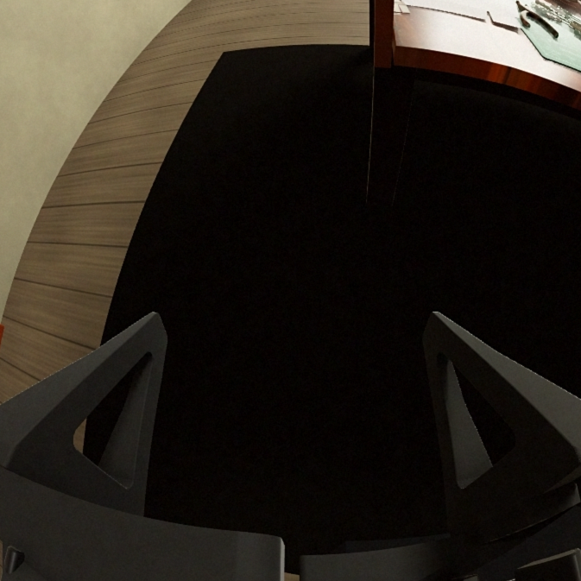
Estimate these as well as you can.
What is the distance between the camera and the point at x=564, y=55?
(A) 9.2 inches
(B) 19.2 inches
(C) 40.0 inches
-> (A)
What's the distance from my viewpoint to the point at x=133, y=423?
(A) 7.1 inches
(B) 3.6 inches
(C) 27.0 inches
(D) 13.9 inches
-> (B)
depth from camera for the point at x=503, y=539
(A) 14.0 inches
(B) 2.3 inches
(C) 4.2 inches
(D) 7.7 inches
-> (B)
Find the depth of the point at x=526, y=535.
(A) 2.3 inches
(B) 3.8 inches
(C) 10.4 inches
(D) 6.2 inches
-> (A)
What's the range from the camera to the point at x=135, y=454?
(A) 1.9 inches
(B) 3.4 inches
-> (B)
How far away from the viewer does the point at x=453, y=471 sit?
(A) 3.3 inches
(B) 1.6 inches
-> (A)
How far from the point at x=564, y=55 is the point at x=145, y=346?
(A) 21.9 inches
(B) 45.4 inches
-> (A)
